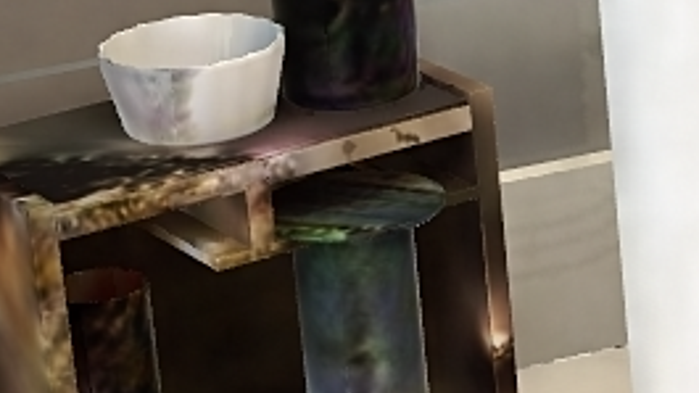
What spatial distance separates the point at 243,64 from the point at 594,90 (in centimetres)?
28.8

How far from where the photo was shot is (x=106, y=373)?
156.9 centimetres

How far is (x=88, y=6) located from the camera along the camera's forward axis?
168.1 centimetres

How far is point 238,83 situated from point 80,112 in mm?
111

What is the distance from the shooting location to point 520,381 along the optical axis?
178.1 centimetres

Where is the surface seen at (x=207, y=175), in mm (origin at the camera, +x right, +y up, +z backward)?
(-63, 9, -1534)

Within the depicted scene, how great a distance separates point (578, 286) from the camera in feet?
5.88

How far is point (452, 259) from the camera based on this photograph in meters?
1.65

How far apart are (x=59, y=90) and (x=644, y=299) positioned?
0.32m

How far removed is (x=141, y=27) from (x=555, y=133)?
0.871 ft

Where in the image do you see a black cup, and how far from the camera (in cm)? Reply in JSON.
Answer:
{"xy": [346, 27], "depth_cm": 158.0}

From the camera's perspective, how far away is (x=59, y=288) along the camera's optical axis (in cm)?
151.1

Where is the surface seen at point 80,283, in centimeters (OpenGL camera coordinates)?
(-12.4, -4.0, -159.9)

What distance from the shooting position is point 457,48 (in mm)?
1750

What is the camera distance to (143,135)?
1.57 meters

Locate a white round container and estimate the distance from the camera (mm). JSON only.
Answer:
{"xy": [188, 75], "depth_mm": 1547}
